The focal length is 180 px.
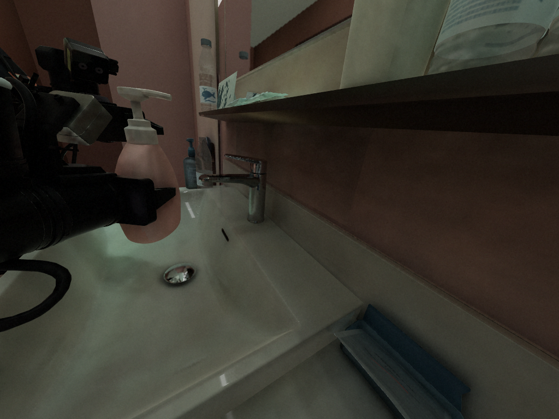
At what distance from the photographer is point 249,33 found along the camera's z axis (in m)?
0.51

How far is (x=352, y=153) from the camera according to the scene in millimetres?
287

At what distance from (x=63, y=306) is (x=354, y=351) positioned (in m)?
0.43

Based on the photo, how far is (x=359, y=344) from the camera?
0.698ft

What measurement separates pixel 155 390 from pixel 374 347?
0.840ft

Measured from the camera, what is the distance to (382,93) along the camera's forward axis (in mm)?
138

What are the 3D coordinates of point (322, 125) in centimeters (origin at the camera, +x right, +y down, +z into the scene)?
(7.7, -15.2, 33.3)

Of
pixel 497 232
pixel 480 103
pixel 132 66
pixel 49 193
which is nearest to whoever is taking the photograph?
pixel 480 103

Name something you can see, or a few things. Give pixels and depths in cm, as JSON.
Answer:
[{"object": "blue-grey open box", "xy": [382, 328], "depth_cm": 24.7}, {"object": "chrome faucet", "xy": [255, 200], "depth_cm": 43.5}, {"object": "clear water bottle", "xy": [204, 65], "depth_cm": 64.1}]

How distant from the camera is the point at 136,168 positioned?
234mm

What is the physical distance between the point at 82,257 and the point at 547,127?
2.146ft

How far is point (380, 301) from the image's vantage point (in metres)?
0.26

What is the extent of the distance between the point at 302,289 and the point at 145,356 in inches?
9.35

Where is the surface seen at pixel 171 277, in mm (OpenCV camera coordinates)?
(-236, 149, 402)

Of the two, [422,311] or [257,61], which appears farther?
[257,61]

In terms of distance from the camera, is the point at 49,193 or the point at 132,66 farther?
the point at 132,66

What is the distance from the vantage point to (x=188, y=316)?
1.084 feet

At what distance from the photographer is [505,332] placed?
0.539 feet
